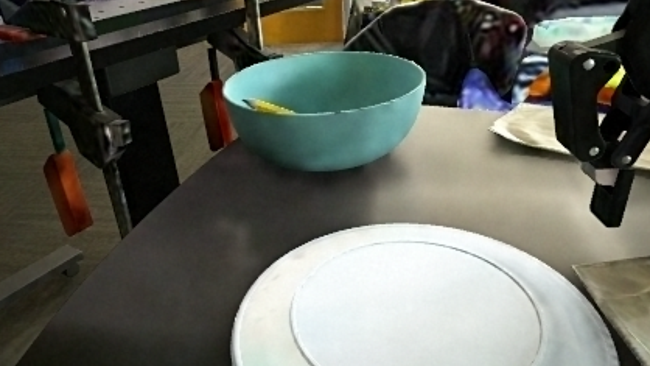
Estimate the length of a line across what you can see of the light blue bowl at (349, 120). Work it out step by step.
True span ≈ 15.1 cm
Edge pixels: (227, 111), (419, 111)
Span in pixels = 419 − 227 = 192 px
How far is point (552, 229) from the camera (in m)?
0.34
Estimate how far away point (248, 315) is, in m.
0.29
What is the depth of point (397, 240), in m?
0.33
